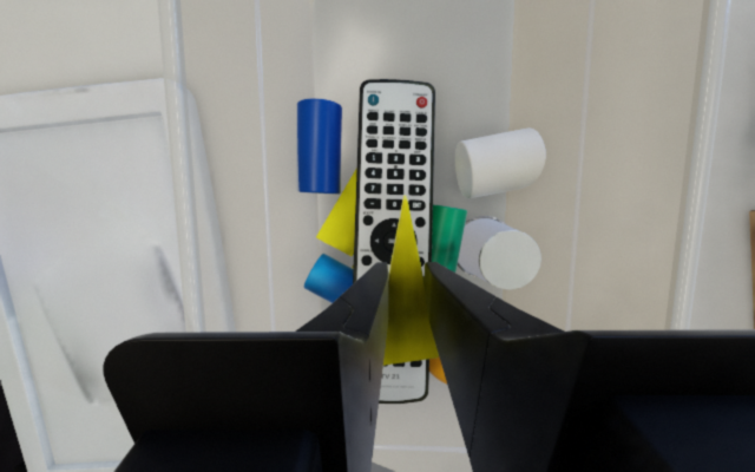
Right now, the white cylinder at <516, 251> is 97 millimetres from the gripper tips.
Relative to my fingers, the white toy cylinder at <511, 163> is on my right.
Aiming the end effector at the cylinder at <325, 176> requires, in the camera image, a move up.
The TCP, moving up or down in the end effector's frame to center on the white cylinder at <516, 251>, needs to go 18 millimetres down.
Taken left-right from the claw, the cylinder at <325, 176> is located 45 millimetres to the left.
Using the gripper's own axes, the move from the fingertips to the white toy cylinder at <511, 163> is 72 millimetres to the right, 29 millimetres up and 88 millimetres forward.
